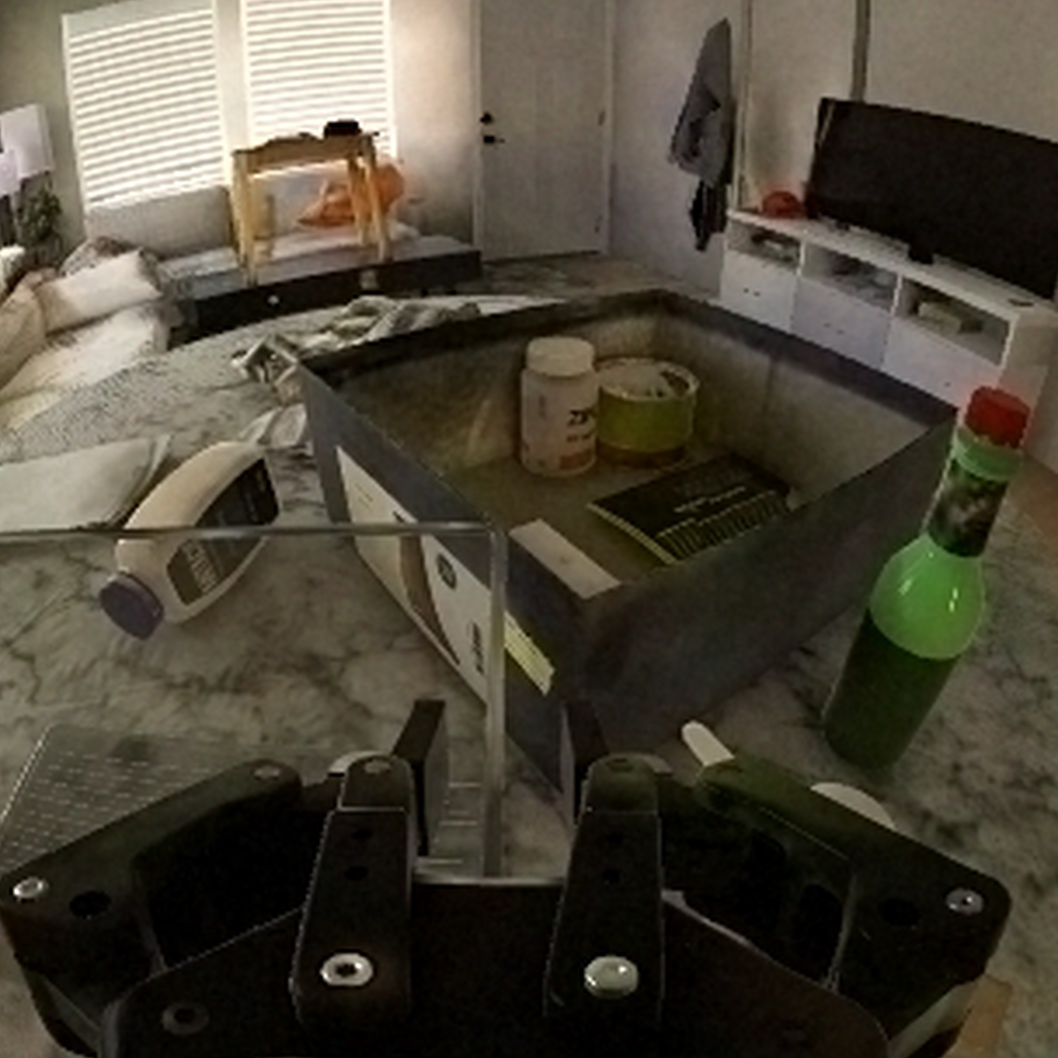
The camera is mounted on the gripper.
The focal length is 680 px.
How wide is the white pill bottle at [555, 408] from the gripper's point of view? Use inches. roughly 2.0 inches
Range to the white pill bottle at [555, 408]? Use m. Close to 0.456 metres.
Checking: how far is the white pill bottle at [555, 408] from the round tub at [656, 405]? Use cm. About 7.3 centimetres.
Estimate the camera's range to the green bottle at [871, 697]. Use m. 0.261 metres or so.
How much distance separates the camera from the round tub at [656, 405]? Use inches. Approximately 18.3 inches.
